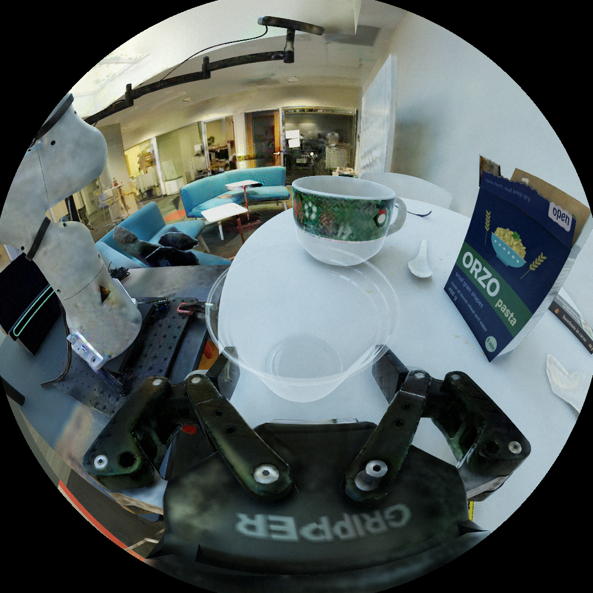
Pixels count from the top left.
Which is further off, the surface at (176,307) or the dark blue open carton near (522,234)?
the surface at (176,307)
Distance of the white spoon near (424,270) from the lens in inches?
9.2 inches
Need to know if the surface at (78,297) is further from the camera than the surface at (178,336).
no
